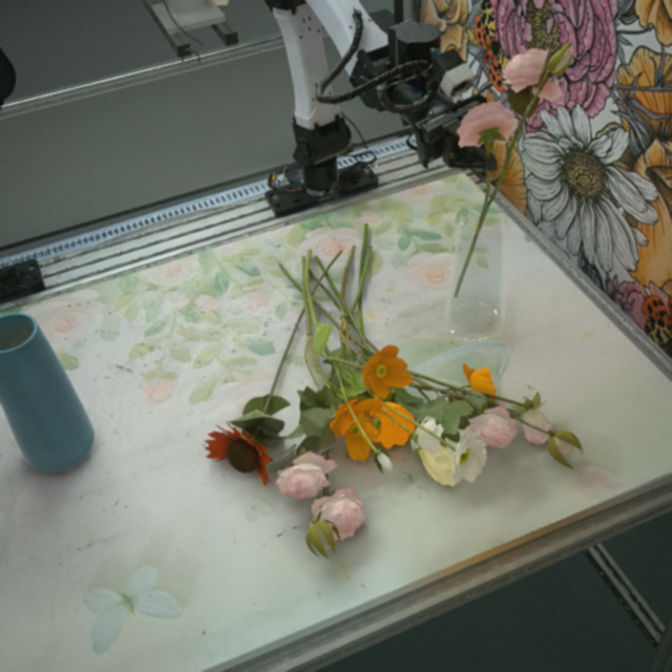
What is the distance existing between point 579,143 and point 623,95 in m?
0.141

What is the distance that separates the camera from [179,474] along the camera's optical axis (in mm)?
1113

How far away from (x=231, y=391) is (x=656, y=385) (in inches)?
23.22

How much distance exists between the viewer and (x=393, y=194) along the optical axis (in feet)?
5.007

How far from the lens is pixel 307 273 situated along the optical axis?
4.444 ft

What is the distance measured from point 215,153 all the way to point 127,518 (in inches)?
32.78

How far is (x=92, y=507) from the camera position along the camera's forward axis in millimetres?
1084

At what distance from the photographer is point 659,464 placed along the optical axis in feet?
3.533

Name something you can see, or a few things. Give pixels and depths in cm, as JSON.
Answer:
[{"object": "clear glass vase", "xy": [473, 306], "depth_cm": 120.2}, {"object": "orange sunflower", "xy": [247, 453], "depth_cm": 108.6}, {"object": "orange poppy spray", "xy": [392, 370], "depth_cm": 102.2}, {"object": "pale pink flower spray", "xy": [345, 515], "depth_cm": 100.1}, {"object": "white flower", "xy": [471, 464], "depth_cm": 100.9}, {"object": "blue vase", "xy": [43, 421], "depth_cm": 105.9}]

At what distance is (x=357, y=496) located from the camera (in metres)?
1.071

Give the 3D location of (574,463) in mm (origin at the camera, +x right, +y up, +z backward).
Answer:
(304, -162, -1086)

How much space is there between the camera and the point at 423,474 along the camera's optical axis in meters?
1.089

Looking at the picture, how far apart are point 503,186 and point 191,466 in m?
0.805

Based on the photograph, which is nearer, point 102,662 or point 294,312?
point 102,662

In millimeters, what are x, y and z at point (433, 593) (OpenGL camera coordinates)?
(115, -305, -1008)

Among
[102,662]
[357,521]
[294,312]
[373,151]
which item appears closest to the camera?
[102,662]

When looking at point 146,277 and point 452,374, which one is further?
point 146,277

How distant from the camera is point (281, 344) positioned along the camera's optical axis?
1.272m
